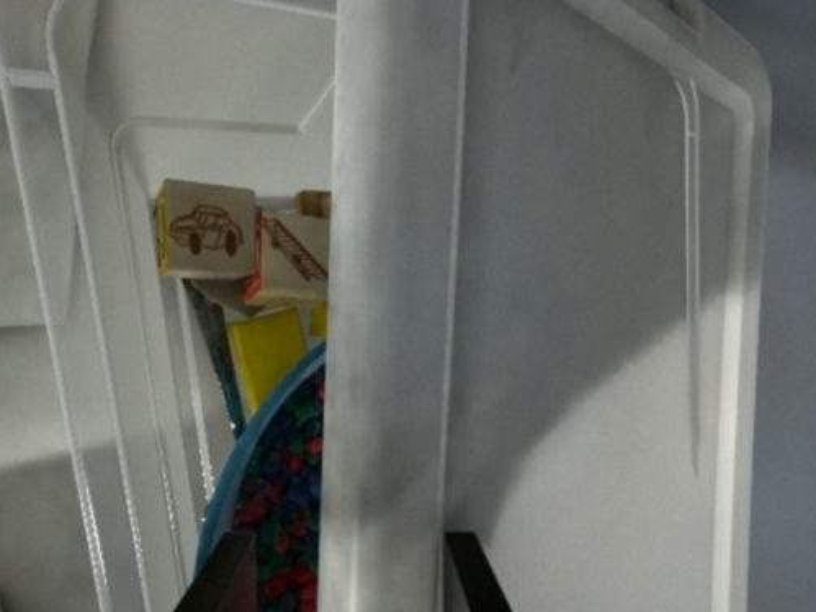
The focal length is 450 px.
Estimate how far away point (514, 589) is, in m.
0.122
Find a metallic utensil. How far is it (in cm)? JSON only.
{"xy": [224, 377], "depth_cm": 18.6}
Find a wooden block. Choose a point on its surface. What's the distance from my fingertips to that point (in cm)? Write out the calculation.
Where the fingertips would meet: at (351, 564), depth ≈ 10.6 cm
Wooden block: at (190, 231), depth ≈ 14.9 cm
Forward = object depth - fingertip depth = 14.9 - 10.6 = 4.3 cm
Right of the fingertips ≈ -5.5 cm
Down from the fingertips ≈ -8.8 cm
Distance = √(forward² + right² + down²) = √(4.3² + (-5.5)² + (-8.8)²) = 11.2 cm
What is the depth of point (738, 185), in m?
0.179
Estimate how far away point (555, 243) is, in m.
0.121
